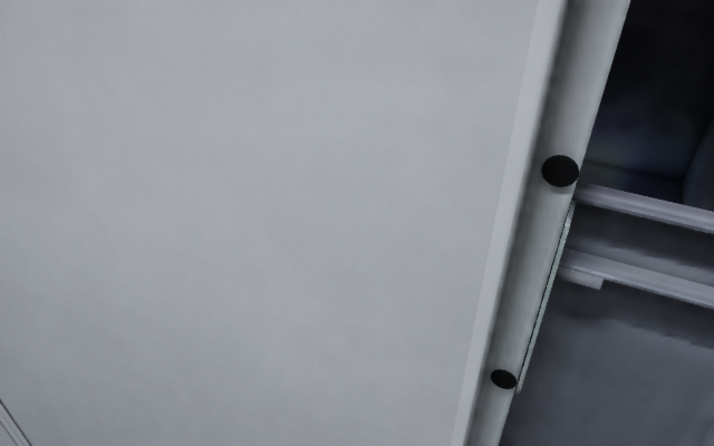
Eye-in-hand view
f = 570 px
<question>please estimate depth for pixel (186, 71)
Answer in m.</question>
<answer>0.28 m</answer>
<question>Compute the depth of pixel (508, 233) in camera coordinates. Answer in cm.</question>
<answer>25 cm</answer>
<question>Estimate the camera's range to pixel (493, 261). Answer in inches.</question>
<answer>11 in</answer>
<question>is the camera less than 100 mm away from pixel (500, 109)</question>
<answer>nope</answer>
